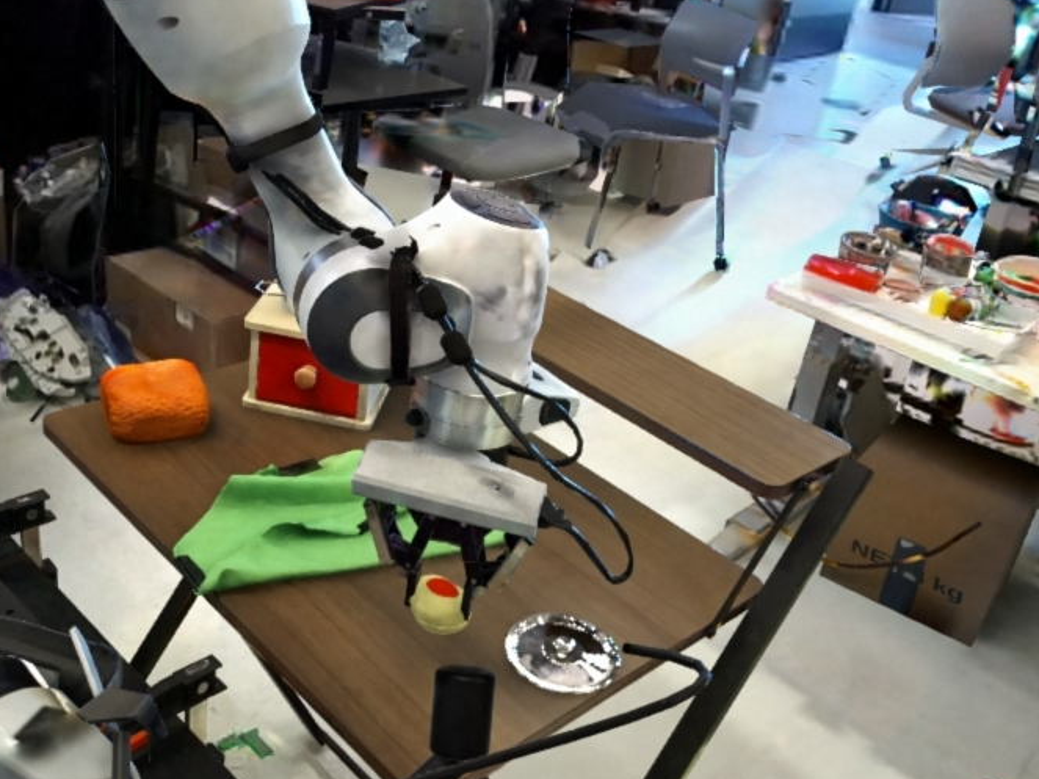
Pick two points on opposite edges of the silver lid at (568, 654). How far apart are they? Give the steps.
Physical size ~ 9.9 cm
Endpoints: (506, 634), (617, 671)
Apparent size = sqrt((617 - 506)**2 + (671 - 634)**2) = 117 px
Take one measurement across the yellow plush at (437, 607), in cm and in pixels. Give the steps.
Physical size ~ 5.0 cm
Endpoints: (433, 575), (442, 634)
Apparent size = sqrt((442 - 433)**2 + (634 - 575)**2) = 60 px
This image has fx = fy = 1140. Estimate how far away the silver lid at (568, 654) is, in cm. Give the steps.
Depth = focal length * physical size / apparent size = 1140 * 9.9 / 117 = 96.5 cm
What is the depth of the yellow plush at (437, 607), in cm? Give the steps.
Depth = focal length * physical size / apparent size = 1140 * 5.0 / 60 = 95.0 cm
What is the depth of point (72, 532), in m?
2.187
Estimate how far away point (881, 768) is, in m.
1.894
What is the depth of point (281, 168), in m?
0.806
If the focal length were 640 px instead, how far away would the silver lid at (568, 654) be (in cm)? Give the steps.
Depth = focal length * physical size / apparent size = 640 * 9.9 / 117 = 54.2 cm
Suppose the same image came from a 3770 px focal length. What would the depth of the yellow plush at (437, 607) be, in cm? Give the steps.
Depth = focal length * physical size / apparent size = 3770 * 5.0 / 60 = 314.2 cm
